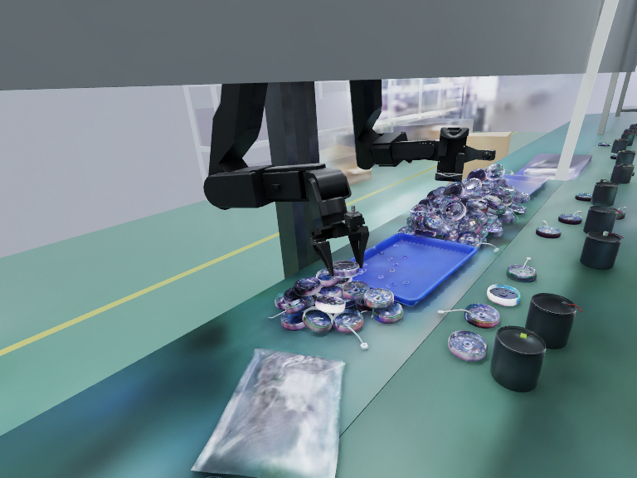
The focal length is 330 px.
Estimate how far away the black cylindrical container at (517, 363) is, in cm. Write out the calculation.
Actual span ≈ 9.8 cm
Opposite edges: (509, 389), (524, 327)
Apparent span = sqrt((524 - 509)^2 + (389 - 327)^2) = 64 px
Depth = focal length * actual span / apparent span = 330 * 9.8 / 64 = 50.5 cm
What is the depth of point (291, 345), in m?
0.66
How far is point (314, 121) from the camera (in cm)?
98.5
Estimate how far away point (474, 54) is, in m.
0.53
